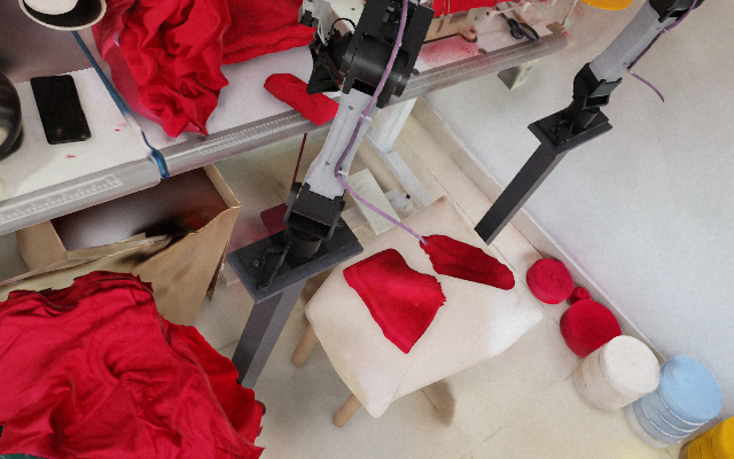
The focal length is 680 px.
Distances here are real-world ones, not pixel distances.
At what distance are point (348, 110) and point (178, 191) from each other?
752mm

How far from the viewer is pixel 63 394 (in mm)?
1062

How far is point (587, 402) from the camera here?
6.894 ft

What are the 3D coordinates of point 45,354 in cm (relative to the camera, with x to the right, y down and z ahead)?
(-52.2, 20.2, 111.0)

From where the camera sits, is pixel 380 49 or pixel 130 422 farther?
pixel 130 422

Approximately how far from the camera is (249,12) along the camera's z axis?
1.389 m

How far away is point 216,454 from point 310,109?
0.660 meters

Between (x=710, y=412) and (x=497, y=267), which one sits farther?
(x=710, y=412)

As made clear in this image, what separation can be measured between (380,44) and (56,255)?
910mm

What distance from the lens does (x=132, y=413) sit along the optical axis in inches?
43.94

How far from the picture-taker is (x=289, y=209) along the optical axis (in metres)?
1.086

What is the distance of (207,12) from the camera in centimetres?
121.3

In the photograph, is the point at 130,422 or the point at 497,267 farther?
the point at 497,267

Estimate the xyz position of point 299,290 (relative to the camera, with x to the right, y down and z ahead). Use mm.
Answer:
(-124, 113, 1260)

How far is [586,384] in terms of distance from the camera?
2082 mm

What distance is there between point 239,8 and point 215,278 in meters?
0.744

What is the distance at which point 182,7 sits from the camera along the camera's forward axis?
1.199 meters

